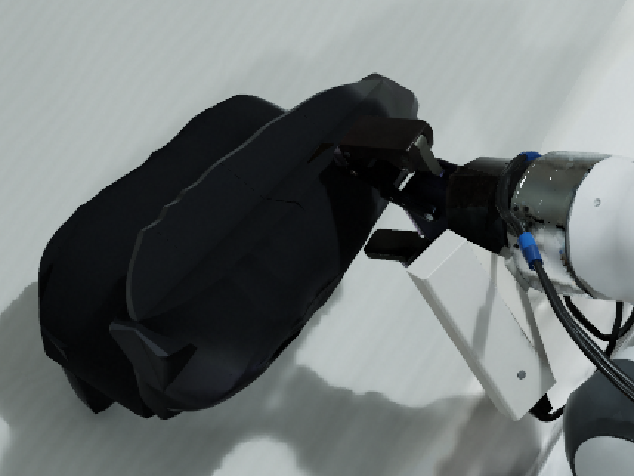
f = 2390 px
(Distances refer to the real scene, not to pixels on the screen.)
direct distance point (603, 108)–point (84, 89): 0.41 m
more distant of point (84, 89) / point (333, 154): Point (84, 89)
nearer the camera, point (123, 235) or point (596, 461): Point (596, 461)
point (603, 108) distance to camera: 1.84 m
